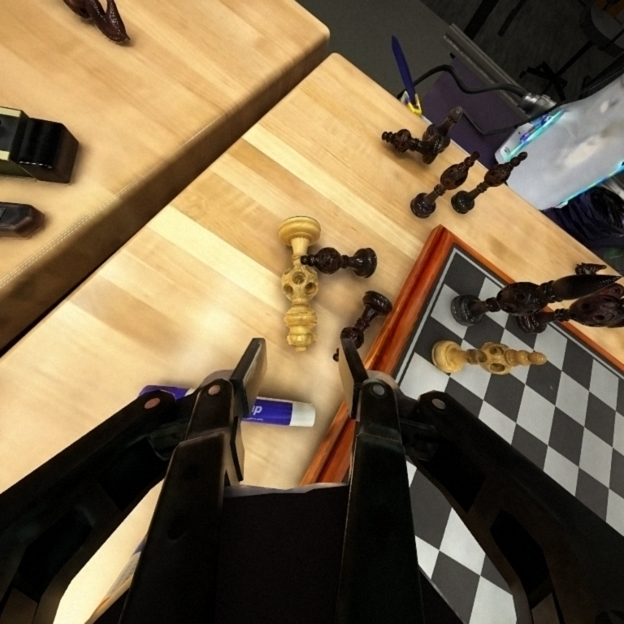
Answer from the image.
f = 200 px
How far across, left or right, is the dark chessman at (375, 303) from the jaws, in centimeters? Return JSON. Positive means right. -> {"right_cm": 5.9}
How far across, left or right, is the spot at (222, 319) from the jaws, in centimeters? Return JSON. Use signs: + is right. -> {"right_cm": -6.9}
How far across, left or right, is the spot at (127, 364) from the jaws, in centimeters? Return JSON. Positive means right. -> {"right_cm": -12.9}
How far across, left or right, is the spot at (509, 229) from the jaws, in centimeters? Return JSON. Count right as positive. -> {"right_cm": 27.0}
